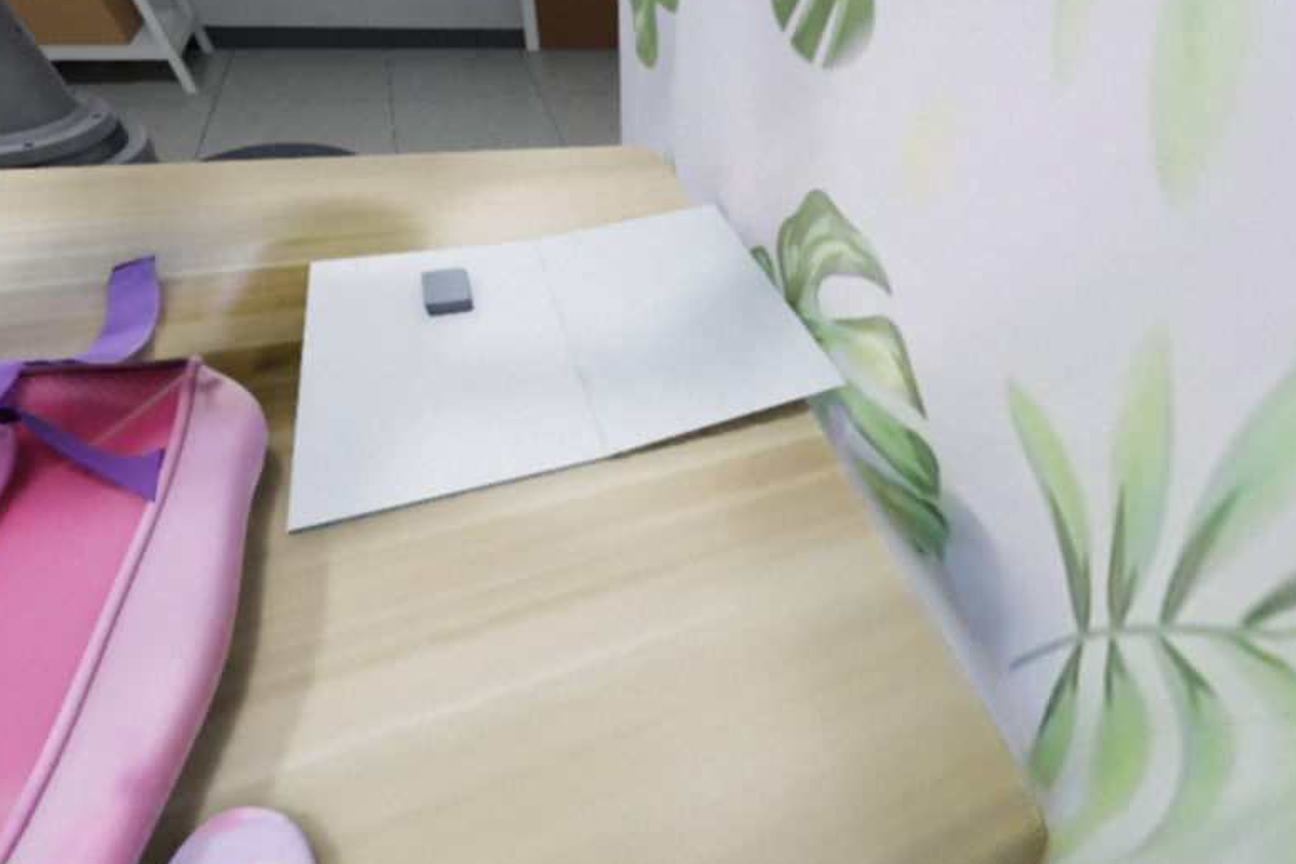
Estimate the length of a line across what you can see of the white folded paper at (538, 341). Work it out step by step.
Actual size ≈ 29.8 cm
Edges: (298, 399), (774, 286)
Apparent size = √((774 − 298)² + (399 − 286)²) = 489 px
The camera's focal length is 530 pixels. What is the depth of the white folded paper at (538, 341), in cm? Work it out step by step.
Distance = focal length × actual size / apparent size = 530 × 29.8 / 489 = 32.3 cm
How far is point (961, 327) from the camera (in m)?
0.262
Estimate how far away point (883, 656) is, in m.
0.243
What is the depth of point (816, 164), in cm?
35.2
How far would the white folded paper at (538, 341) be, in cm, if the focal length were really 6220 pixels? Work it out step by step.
Distance = focal length × actual size / apparent size = 6220 × 29.8 / 489 = 379.1 cm
